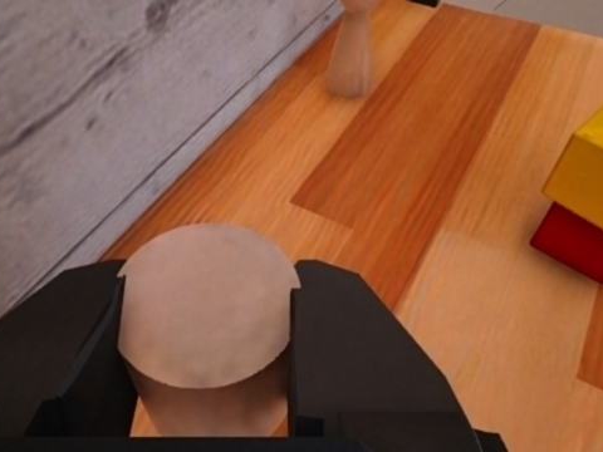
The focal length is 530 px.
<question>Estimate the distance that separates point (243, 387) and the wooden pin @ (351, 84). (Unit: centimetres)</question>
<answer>22.2</answer>
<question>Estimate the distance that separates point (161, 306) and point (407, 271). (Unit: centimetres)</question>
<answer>14.4</answer>
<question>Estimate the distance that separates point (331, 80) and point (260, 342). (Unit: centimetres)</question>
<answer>22.1</answer>
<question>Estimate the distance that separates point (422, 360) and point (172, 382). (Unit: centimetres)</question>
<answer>3.2</answer>
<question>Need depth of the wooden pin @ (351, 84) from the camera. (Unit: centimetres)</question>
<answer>27.1</answer>
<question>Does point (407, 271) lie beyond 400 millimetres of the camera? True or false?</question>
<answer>false</answer>
